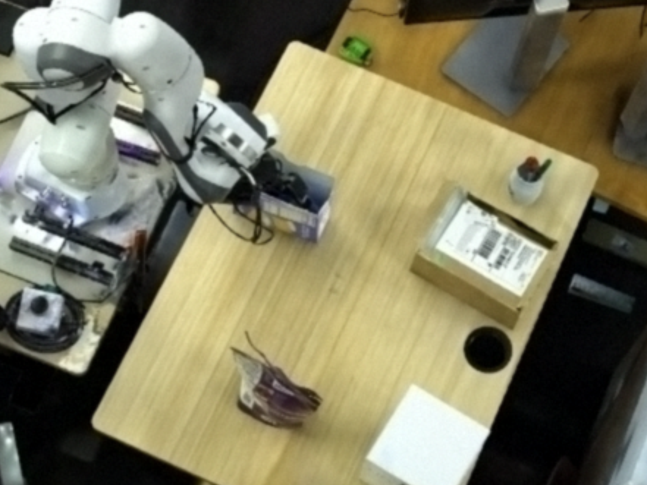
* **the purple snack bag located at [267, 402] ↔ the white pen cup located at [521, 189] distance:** 0.66 m
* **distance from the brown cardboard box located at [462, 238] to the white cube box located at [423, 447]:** 0.43 m
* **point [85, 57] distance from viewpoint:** 2.64 m
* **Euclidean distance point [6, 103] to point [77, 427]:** 0.93 m
